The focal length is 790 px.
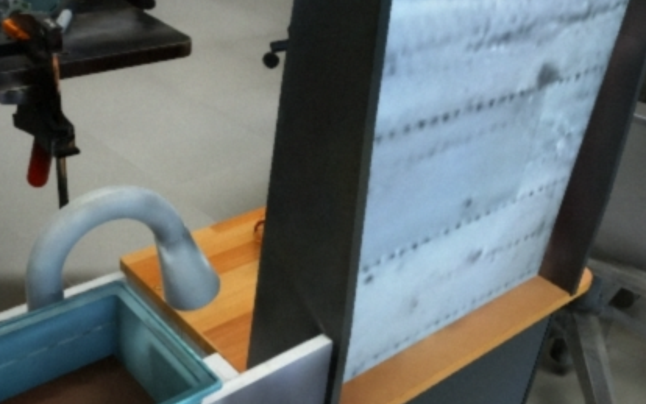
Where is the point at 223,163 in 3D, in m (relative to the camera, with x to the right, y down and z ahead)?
(-0.273, -0.107, 2.166)

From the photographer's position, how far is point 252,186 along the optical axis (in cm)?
207.2

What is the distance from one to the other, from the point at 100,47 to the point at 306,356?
46.8 cm

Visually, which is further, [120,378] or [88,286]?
[88,286]

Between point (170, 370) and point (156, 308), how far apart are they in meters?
0.32

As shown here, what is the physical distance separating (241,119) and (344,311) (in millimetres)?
1953

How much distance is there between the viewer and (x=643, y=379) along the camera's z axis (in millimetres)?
1584

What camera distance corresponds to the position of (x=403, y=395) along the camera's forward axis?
2.113ft

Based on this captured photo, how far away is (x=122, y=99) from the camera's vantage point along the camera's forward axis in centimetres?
245.4

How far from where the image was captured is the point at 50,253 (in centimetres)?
43.0

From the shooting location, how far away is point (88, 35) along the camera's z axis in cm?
86.2

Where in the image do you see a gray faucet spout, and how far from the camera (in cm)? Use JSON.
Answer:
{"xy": [44, 273], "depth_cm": 43.3}

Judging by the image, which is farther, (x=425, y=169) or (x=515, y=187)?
(x=515, y=187)

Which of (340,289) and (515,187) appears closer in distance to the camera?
(340,289)

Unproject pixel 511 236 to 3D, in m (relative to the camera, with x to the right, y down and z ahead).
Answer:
(0.173, 0.031, 0.731)

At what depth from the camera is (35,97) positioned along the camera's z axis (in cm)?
77.0

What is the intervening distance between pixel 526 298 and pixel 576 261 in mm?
61

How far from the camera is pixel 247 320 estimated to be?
2.298 feet
